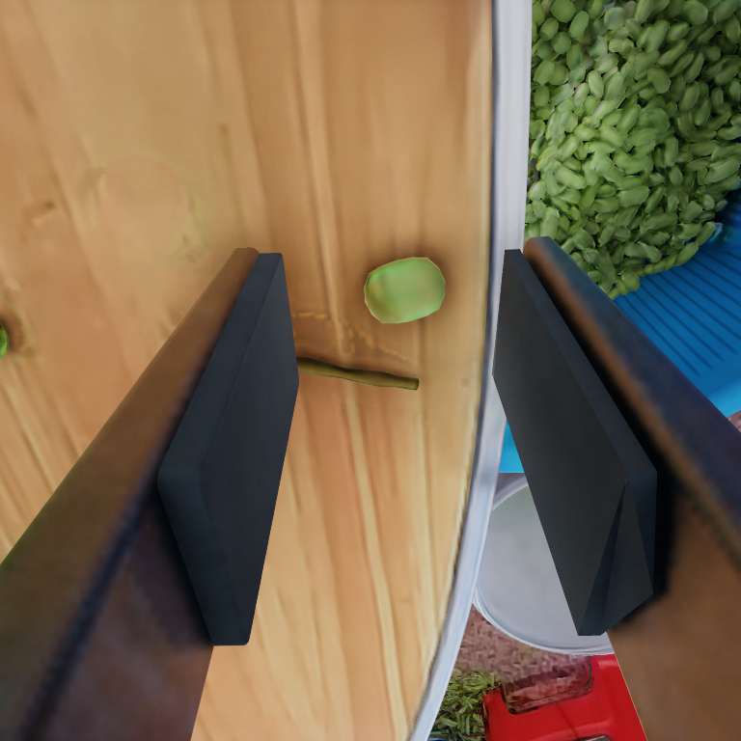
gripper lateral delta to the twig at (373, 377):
3 mm to the left
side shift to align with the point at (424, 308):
6 mm to the right
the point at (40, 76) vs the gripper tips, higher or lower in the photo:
higher
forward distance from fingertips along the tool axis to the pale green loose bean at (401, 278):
12 mm
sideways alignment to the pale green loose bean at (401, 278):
2 mm to the right
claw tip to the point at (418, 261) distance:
15 mm
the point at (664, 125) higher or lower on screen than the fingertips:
higher
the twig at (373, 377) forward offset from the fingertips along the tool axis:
14 mm
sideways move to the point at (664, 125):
183 mm to the right
